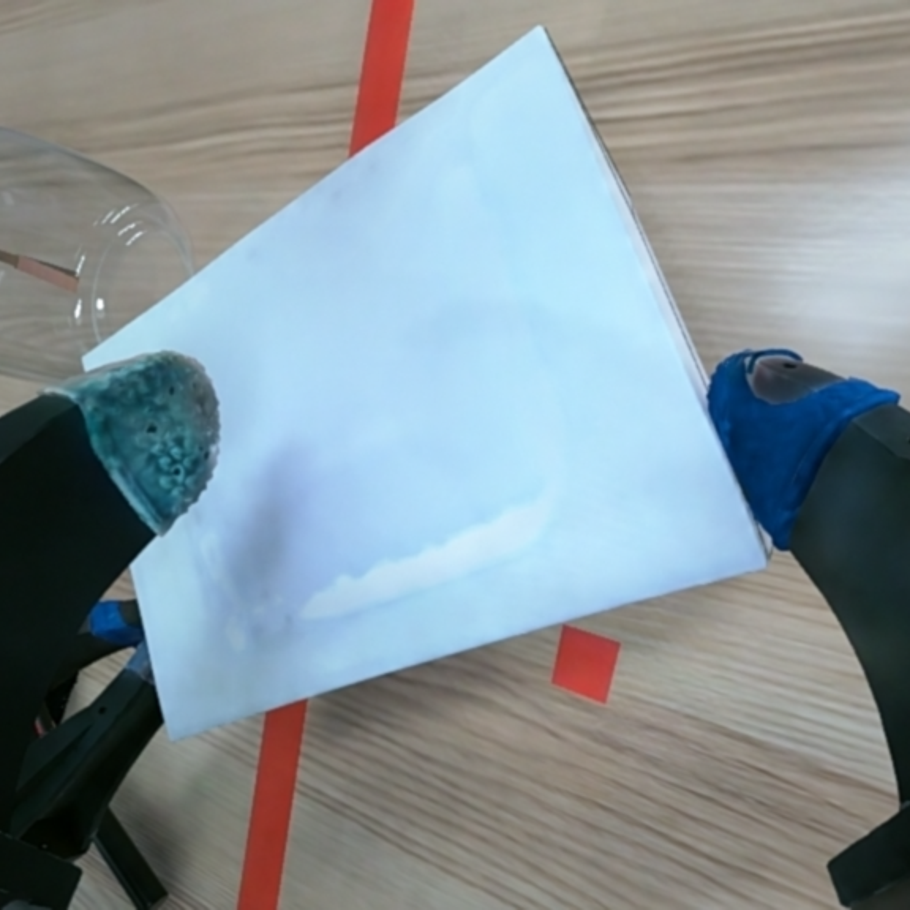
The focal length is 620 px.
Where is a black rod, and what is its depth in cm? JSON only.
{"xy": [150, 890], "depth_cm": 25.7}
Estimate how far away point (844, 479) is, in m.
0.089
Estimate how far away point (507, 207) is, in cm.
12.3
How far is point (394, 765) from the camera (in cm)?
22.1
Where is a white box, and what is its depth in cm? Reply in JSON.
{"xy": [351, 525], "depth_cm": 13.7}
